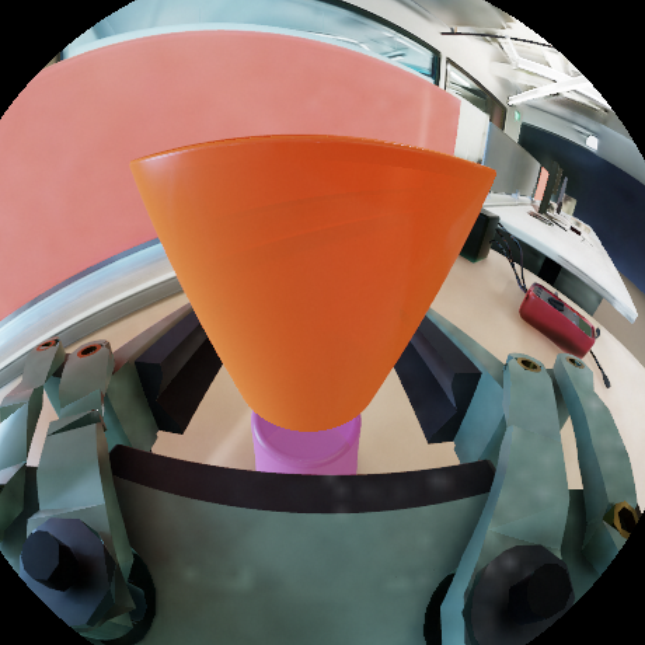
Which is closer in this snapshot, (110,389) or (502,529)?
(502,529)

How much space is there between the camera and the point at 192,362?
7.1cm

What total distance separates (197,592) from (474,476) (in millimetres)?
32

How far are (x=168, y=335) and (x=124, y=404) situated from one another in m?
0.023

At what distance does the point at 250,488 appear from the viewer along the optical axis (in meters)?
0.023

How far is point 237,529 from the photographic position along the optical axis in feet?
0.060

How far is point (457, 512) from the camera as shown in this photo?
2.0cm

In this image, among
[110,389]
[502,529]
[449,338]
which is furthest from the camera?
[449,338]

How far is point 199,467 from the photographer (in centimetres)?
2.5

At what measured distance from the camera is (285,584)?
0.044ft

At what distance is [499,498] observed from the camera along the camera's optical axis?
0.055 ft

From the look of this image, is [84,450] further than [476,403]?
No

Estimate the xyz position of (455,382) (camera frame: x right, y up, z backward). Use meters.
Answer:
(0.028, -0.012, -0.050)

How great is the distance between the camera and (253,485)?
2.4cm

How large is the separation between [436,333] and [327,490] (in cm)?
5.7

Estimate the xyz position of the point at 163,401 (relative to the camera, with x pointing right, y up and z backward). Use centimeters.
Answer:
(-3.8, -1.9, -5.3)

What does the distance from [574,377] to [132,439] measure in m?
0.097
